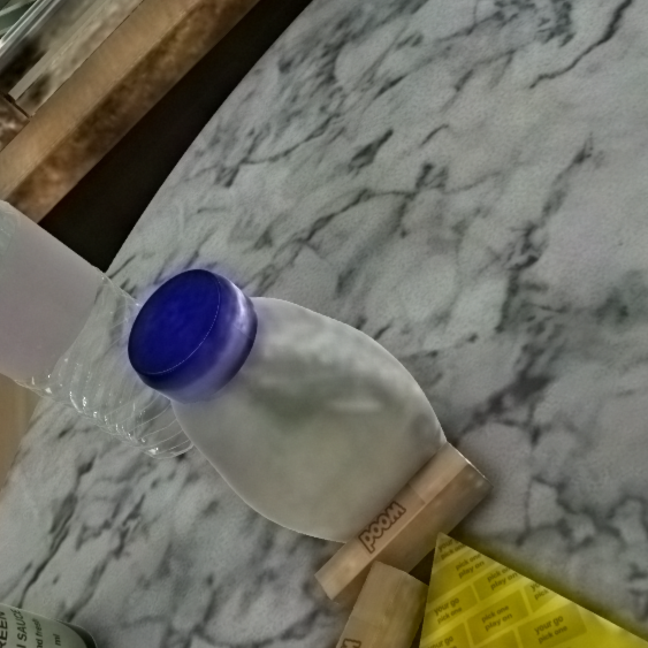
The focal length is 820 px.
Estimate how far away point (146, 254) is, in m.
0.530
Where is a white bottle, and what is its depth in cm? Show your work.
Location: (340, 406)
Edges: (233, 490), (374, 340)
Apparent size = √((374 - 233)² + (490 - 340)²) = 206 px
Physical size ≈ 7.1 cm
Distance from the camera = focal length · physical size / apparent size = 820 · 7.1 / 206 = 28.3 cm
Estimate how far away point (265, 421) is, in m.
0.260
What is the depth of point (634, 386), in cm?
31.5
